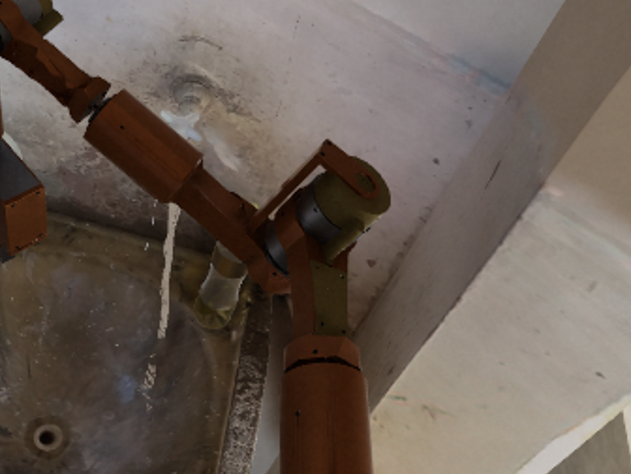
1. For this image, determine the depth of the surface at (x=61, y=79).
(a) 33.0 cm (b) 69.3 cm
(b) 69.3 cm
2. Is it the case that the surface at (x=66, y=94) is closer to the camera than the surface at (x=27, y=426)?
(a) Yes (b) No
(a) Yes
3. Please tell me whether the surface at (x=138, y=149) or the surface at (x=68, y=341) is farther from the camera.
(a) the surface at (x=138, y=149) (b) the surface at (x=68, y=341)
(b) the surface at (x=68, y=341)
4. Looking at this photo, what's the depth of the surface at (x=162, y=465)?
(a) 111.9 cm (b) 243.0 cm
(a) 111.9 cm
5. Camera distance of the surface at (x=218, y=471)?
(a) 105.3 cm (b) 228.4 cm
(a) 105.3 cm
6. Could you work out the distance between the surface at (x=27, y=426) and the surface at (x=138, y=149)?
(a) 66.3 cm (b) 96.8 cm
(a) 66.3 cm
